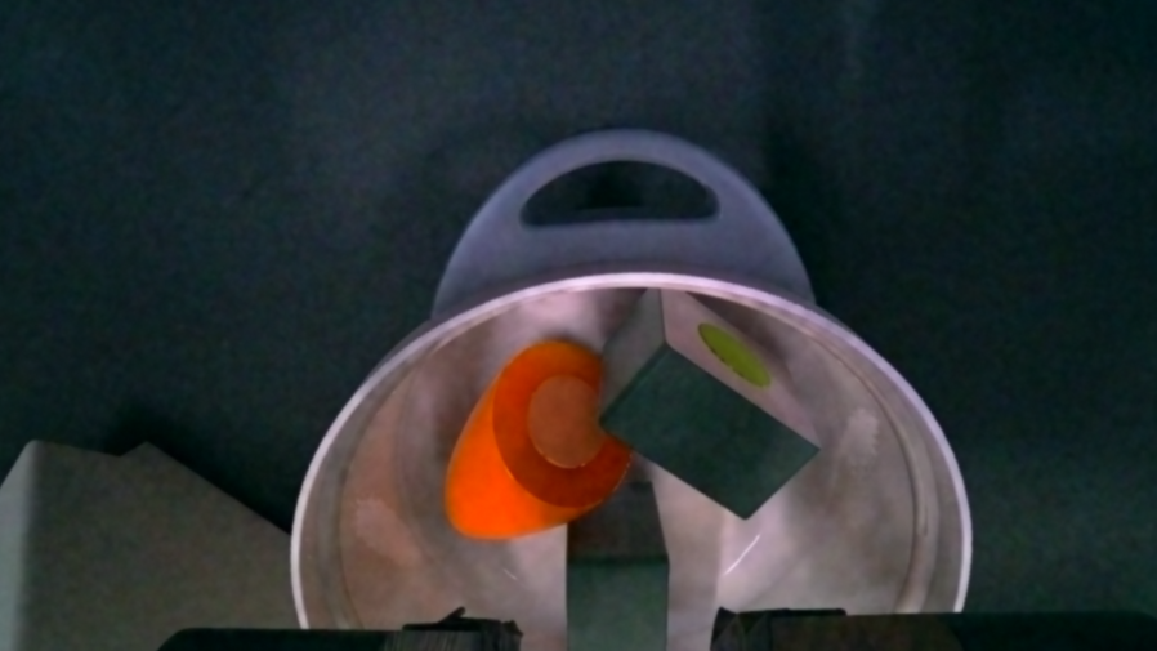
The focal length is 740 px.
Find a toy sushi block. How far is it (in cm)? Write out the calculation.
Position in the image: (616, 562)
Edges: (565, 592), (668, 592)
Size in pixels = 668 − 565 = 103 px
Actual size ≈ 2.1 cm
Distance = focal length × actual size ÷ size in pixels = 740 × 2.1 ÷ 103 = 15.1 cm
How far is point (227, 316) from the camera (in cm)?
16.9
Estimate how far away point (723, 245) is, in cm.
11.2
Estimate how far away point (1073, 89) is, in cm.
15.0
